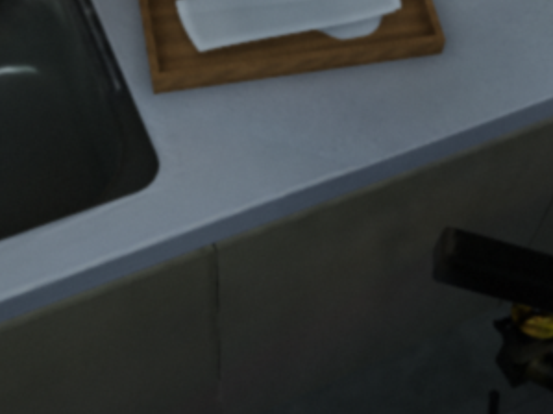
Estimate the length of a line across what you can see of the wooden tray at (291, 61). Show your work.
Physical span ~ 30.0 cm
Endpoints: (151, 81), (445, 41)
Apparent span = sqrt((445 - 151)**2 + (81 - 41)**2) = 297 px
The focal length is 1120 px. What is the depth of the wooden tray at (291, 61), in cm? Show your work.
Distance from the camera = focal length * physical span / apparent span = 1120 * 30.0 / 297 = 113.1 cm
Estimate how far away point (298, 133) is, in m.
1.103
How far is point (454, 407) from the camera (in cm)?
184.3
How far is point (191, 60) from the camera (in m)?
1.125
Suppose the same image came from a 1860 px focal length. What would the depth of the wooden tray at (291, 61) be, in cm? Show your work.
Distance from the camera = focal length * physical span / apparent span = 1860 * 30.0 / 297 = 187.9 cm
